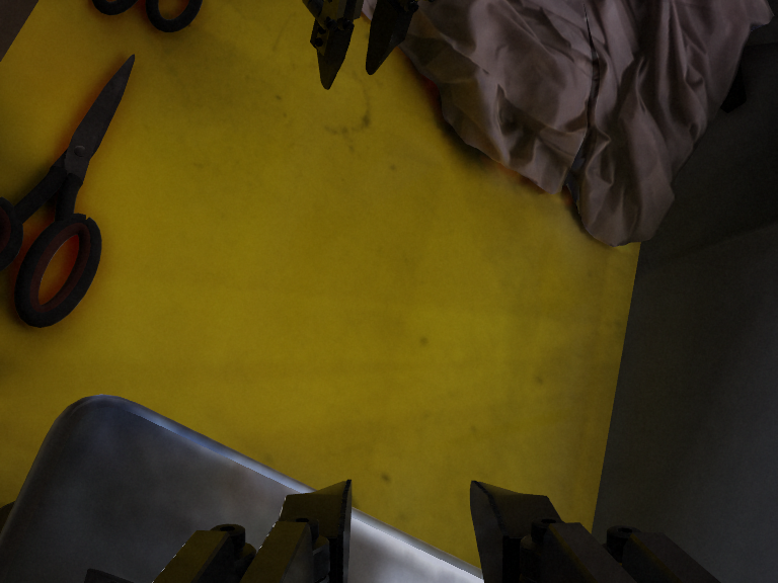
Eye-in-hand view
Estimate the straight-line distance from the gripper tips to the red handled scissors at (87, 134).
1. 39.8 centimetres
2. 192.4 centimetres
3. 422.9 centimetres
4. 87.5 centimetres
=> 1. 39.8 centimetres
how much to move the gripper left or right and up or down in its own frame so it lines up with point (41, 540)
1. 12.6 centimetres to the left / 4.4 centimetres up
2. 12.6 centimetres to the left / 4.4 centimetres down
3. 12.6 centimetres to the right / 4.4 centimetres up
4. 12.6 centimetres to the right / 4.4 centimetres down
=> 2. 12.6 centimetres to the left / 4.4 centimetres down
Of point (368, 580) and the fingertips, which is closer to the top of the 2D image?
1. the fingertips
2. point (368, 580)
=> 1. the fingertips
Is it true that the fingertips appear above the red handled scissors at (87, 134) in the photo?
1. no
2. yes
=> 1. no
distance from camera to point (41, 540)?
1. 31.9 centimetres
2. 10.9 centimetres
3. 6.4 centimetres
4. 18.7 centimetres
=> 1. 31.9 centimetres
